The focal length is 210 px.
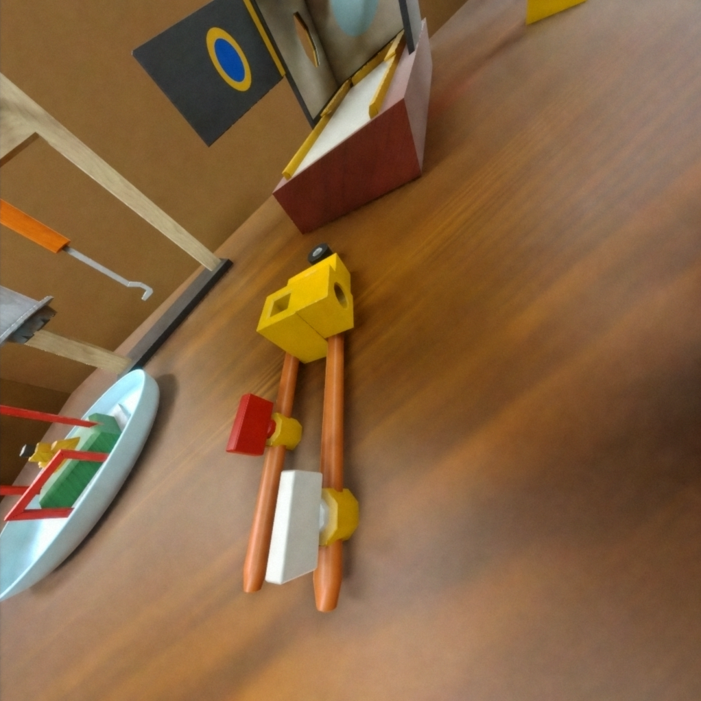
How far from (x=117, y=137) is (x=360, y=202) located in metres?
0.499

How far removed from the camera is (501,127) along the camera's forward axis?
6.17 inches

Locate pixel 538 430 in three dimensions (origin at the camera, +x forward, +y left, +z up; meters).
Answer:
(0.064, -0.058, -0.025)

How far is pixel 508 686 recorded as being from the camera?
0.151 feet

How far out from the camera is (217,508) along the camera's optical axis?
11.2 cm

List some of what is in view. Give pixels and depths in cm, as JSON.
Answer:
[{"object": "light blue plate", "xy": [36, 543], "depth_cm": 19.3}, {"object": "hook", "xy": [49, 239], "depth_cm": 22.1}, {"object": "rod assembly", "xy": [306, 312], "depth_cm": 9.8}, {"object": "stand", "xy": [16, 108], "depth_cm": 21.4}]

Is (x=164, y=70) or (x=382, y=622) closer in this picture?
(x=382, y=622)

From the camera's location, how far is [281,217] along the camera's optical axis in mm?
353

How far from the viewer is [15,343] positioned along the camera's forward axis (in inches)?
17.45

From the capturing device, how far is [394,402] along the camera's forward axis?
92 mm

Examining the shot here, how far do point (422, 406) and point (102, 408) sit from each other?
387 mm

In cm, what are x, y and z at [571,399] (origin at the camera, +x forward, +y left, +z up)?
(6.4, -6.8, -1.5)

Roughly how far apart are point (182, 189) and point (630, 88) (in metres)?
0.625

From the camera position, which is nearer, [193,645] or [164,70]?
[193,645]

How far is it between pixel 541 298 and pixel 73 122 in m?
0.680

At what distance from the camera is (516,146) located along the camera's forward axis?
13.7 cm

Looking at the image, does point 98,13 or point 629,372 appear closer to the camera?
point 629,372

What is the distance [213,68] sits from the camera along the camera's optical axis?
0.200 metres
